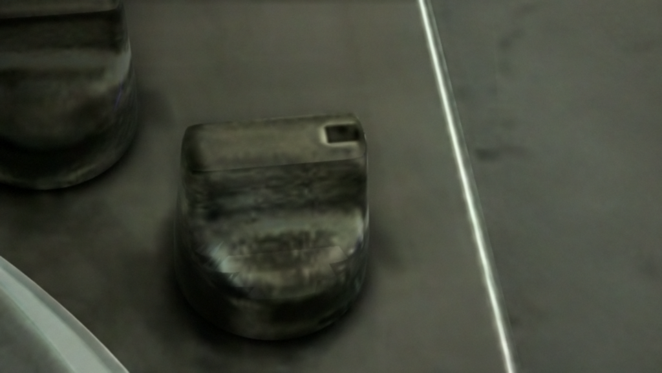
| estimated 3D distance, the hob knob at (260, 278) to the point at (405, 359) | 1.5 in |
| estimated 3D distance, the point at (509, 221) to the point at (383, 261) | 1.5 in |
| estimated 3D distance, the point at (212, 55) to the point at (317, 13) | 1.2 in |
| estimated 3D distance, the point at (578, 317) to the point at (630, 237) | 1.1 in |
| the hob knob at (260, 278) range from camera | 17.1 in |
